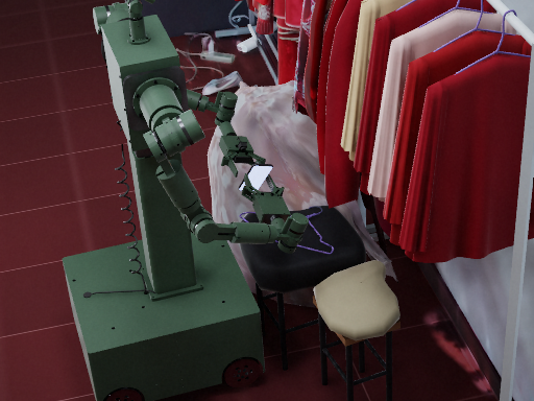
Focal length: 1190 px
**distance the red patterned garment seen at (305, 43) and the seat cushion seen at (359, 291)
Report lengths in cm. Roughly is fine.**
79

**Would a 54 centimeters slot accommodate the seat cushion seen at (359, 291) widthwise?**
Yep

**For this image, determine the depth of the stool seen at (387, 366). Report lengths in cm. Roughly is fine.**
381

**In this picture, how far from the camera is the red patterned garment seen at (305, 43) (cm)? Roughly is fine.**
374

